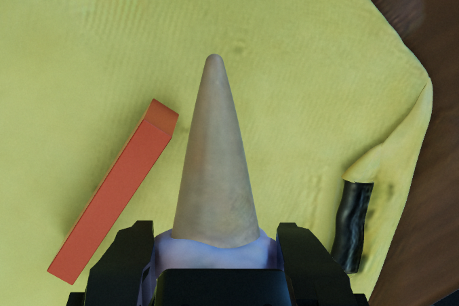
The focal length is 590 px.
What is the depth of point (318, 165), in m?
0.264
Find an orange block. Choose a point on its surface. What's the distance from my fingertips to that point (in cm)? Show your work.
Where the fingertips would meet: at (214, 247), depth ≈ 19.6 cm
Orange block: at (119, 176), depth ≈ 24.1 cm
Ahead = object depth − fingertip depth = 24.1 − 19.6 = 4.5 cm
Right of the fingertips ≈ -3.7 cm
Down from the fingertips ≈ -2.5 cm
Distance = √(ahead² + right² + down²) = √(4.5² + (-3.7)² + (-2.5)²) = 6.3 cm
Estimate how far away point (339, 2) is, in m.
0.231
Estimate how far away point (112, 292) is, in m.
0.153
